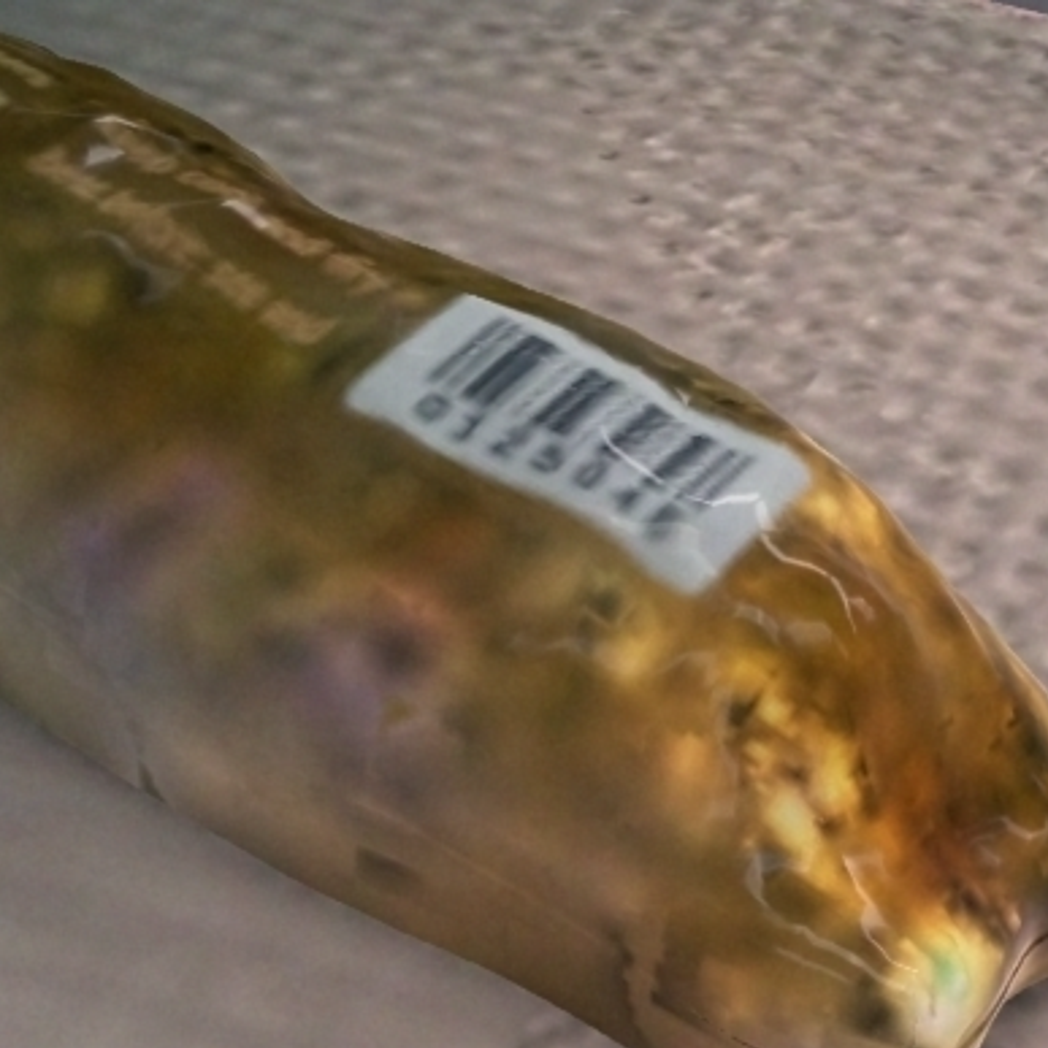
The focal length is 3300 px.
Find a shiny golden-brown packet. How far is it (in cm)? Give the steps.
Location: (255, 524)
Edge pixels: (238, 847), (533, 290)
Span in pixels = √((533 − 238)² + (847 − 290)²) = 630 px
True span ≈ 5.9 cm
Depth = focal length × true span / span in pixels = 3300 × 5.9 / 630 = 30.9 cm
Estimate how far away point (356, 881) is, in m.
0.302
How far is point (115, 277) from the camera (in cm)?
31.0
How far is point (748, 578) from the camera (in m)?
0.284
